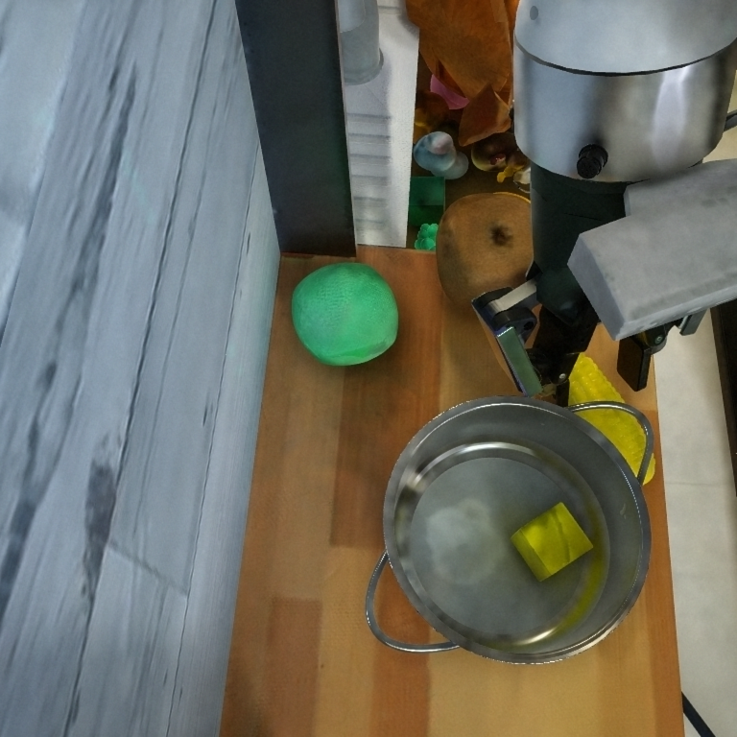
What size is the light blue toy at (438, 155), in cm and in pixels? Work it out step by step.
Actual size: about 4.6 cm
Opposite edges: (423, 136), (456, 178)
Size in pixels = sqrt((456 - 423)^2 + (178 - 136)^2) = 53 px
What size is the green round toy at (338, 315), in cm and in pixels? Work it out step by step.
Actual size: about 6.2 cm
Opposite edges: (295, 330), (394, 297)
Size in pixels = sqrt((394 - 295)^2 + (330 - 297)^2) = 104 px
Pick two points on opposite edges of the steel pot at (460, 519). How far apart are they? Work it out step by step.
Actual size: about 13.6 cm
Opposite edges: (383, 522), (651, 537)
Size in pixels = sqrt((651 - 383)^2 + (537 - 522)^2) = 268 px
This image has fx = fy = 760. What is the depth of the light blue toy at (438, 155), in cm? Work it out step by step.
Distance from the camera = focal length * actual size / size in pixels = 760 * 4.6 / 53 = 66.0 cm
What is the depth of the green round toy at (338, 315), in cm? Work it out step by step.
Distance from the camera = focal length * actual size / size in pixels = 760 * 6.2 / 104 = 45.3 cm
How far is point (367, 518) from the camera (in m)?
0.45
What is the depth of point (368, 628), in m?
0.42
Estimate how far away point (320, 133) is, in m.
0.40
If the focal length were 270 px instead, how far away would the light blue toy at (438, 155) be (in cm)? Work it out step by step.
Distance from the camera = focal length * actual size / size in pixels = 270 * 4.6 / 53 = 23.4 cm
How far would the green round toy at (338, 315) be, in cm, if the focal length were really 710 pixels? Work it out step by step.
Distance from the camera = focal length * actual size / size in pixels = 710 * 6.2 / 104 = 42.3 cm
